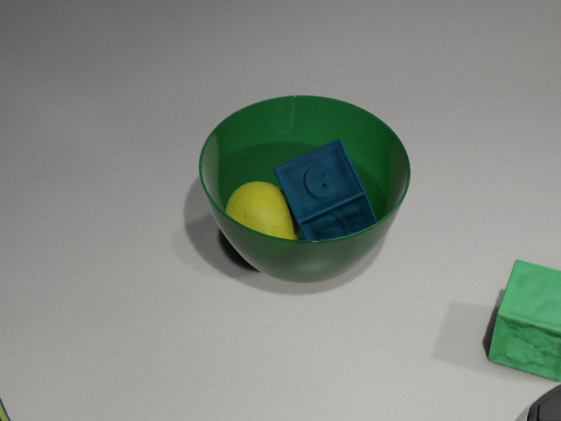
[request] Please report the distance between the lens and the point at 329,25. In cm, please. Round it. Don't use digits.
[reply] One hundred thirty-three centimetres.
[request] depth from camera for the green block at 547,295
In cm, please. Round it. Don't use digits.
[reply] One hundred five centimetres.
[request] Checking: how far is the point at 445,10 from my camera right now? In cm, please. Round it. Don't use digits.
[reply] One hundred thirty-four centimetres.
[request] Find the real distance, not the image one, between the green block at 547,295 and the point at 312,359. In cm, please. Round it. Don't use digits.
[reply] Seventeen centimetres.
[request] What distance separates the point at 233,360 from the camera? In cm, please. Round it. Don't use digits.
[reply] One hundred seven centimetres.
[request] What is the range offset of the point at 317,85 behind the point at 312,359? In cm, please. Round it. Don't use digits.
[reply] Twenty centimetres.
